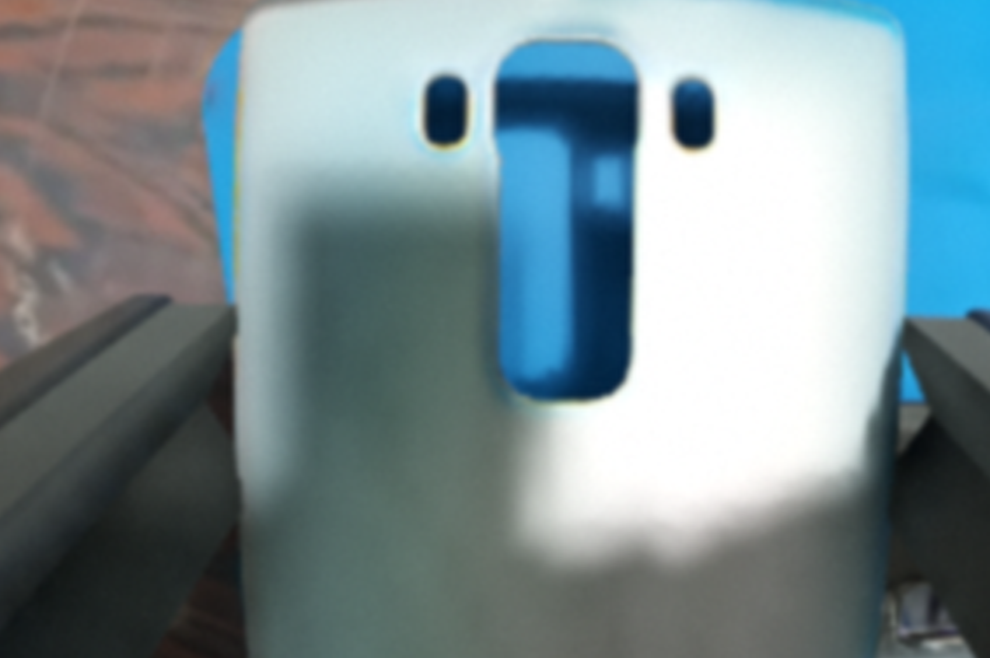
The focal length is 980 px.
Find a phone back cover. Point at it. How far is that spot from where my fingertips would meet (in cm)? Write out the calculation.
Where the fingertips would meet: pixel (568, 379), depth ≈ 10.8 cm
Phone back cover: pixel (460, 631), depth ≈ 9.7 cm
Forward = object depth - fingertip depth = 9.7 - 10.8 = -1.1 cm
Right of the fingertips ≈ -1.1 cm
Down from the fingertips ≈ 2.5 cm
Total distance = √(forward² + right² + down²) = √((-1.1)² + (-1.1)² + 2.5²) = 2.9 cm
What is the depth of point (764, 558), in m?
0.096
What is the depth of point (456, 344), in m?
0.095
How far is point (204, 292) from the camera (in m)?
0.149
